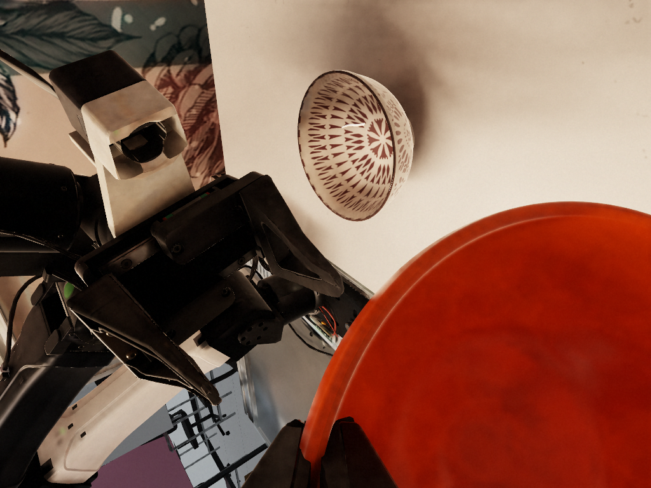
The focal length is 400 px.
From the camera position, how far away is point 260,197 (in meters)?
0.227

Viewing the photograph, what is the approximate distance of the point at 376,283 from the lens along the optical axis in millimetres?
427

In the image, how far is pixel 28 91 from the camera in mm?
517

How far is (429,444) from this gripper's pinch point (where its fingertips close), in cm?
4.5

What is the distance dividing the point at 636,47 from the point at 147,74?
0.589m

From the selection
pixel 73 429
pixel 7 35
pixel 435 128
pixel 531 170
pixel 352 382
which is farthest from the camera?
pixel 7 35

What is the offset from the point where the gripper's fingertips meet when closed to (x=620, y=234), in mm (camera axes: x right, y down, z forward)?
(63, -41, 9)

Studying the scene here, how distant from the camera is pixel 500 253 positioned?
91 millimetres

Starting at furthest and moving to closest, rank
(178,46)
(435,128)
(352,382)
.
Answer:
(178,46)
(435,128)
(352,382)

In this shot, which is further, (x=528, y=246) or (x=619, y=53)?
(x=619, y=53)

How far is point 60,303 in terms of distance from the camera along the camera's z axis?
333mm

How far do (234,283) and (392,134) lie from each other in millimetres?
253

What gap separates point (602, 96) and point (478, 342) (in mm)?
182

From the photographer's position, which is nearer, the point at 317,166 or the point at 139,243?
the point at 139,243

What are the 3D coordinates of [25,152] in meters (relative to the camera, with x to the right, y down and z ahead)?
(-0.404, -0.124, 0.542)

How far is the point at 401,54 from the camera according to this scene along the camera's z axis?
12.15 inches

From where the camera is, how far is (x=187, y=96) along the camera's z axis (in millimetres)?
635

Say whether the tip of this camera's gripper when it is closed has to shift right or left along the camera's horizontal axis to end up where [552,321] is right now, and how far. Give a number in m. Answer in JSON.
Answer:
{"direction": "right", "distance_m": 0.062}

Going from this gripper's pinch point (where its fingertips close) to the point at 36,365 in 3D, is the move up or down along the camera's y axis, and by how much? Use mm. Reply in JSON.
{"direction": "down", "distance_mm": 52}

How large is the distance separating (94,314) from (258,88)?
15.10 inches

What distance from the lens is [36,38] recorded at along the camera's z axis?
499 mm

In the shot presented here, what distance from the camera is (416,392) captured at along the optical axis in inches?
4.16

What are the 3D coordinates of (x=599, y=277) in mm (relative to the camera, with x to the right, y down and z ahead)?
(66, 8, 97)

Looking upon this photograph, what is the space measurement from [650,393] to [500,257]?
0.188ft

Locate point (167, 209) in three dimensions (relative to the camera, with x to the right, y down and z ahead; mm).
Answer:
(-90, -20, 230)

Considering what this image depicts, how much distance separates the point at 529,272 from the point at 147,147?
0.536ft

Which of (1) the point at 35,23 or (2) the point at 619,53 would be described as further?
(1) the point at 35,23
